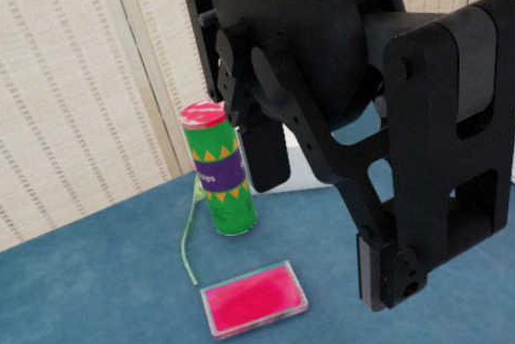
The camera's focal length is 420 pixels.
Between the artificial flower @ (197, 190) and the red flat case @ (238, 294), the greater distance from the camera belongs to the artificial flower.
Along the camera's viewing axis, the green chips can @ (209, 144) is 22.3 inches out.
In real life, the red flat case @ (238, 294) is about 5.1 inches long.
